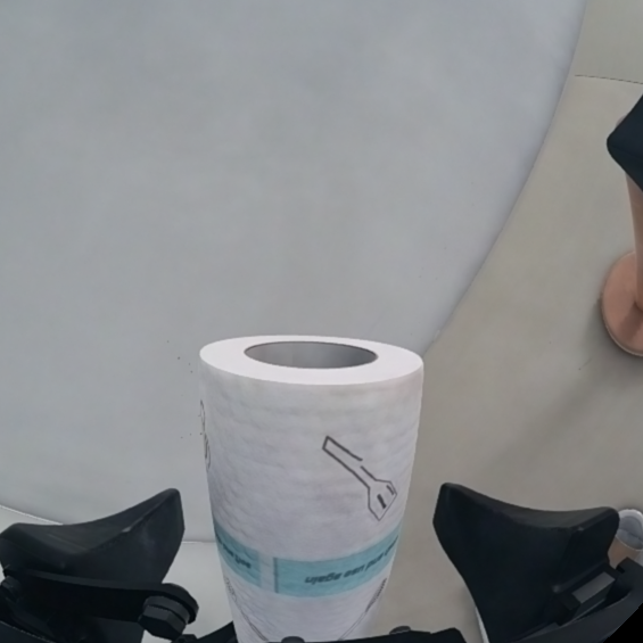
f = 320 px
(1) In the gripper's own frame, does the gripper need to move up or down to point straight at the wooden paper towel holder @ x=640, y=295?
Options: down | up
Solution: up
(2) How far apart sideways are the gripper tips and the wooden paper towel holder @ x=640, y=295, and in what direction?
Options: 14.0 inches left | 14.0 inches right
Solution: 14.0 inches right
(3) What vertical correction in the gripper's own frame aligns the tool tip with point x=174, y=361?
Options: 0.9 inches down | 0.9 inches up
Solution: 0.9 inches up
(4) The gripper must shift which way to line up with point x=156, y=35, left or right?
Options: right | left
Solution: left
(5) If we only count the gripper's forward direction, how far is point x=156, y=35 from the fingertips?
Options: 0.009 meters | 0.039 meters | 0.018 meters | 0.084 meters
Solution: 0.084 meters
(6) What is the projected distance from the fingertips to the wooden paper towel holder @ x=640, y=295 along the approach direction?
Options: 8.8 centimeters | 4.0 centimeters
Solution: 8.8 centimeters
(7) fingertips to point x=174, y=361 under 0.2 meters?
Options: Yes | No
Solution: No
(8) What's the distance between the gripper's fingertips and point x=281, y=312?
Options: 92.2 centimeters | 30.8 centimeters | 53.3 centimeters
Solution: 30.8 centimeters
